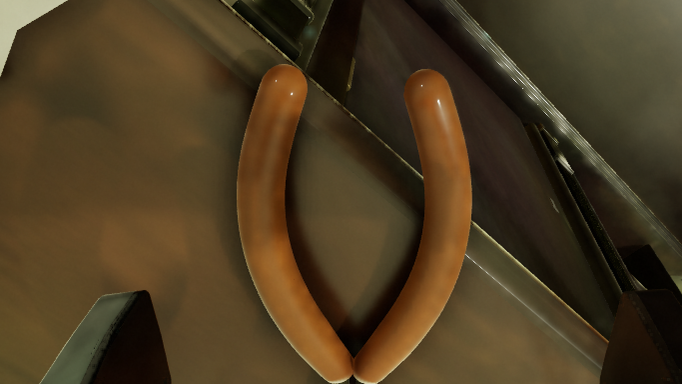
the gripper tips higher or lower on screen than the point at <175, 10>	lower
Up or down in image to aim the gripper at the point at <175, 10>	up
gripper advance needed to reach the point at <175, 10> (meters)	0.03
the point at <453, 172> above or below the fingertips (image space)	above
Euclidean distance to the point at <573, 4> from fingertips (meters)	0.31
